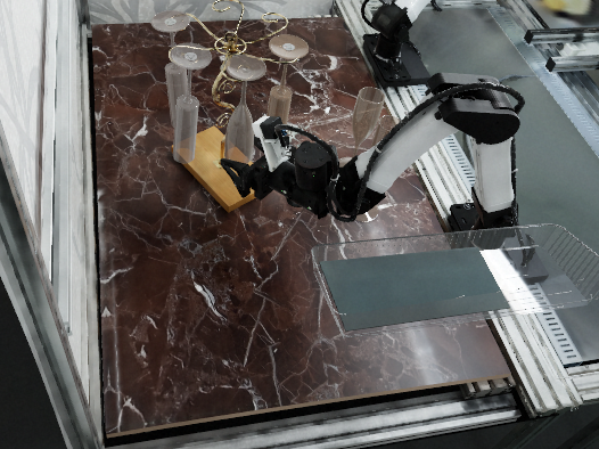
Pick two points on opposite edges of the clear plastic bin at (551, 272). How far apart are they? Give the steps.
True span ≈ 12.1 cm
Opposite edges: (459, 231), (468, 322)
Span in pixels = sqrt((468 - 459)^2 + (322 - 231)^2) = 91 px
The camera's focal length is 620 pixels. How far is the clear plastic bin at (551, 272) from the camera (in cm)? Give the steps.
Distance = focal length * true span / span in pixels = 620 * 12.1 / 91 = 82.4 cm
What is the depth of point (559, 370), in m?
1.093
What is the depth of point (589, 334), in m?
1.154
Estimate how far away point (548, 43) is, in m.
1.780
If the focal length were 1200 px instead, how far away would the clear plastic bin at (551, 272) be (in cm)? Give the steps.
Distance = focal length * true span / span in pixels = 1200 * 12.1 / 91 = 159.6 cm
